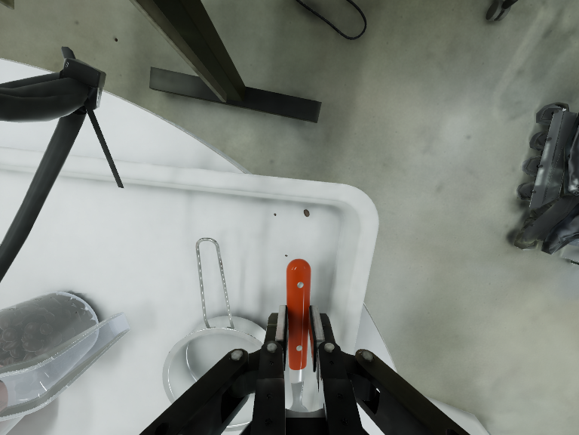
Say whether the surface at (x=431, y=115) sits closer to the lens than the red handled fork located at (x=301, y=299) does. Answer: no
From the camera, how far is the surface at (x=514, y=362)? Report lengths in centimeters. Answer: 102.5 cm, roughly.
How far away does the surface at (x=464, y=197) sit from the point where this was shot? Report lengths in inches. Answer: Approximately 35.0 in.
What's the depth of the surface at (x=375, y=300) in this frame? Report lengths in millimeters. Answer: It's 981 mm away.
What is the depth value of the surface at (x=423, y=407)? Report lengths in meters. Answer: Roughly 0.088 m from the viewpoint.
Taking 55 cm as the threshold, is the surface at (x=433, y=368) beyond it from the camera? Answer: yes
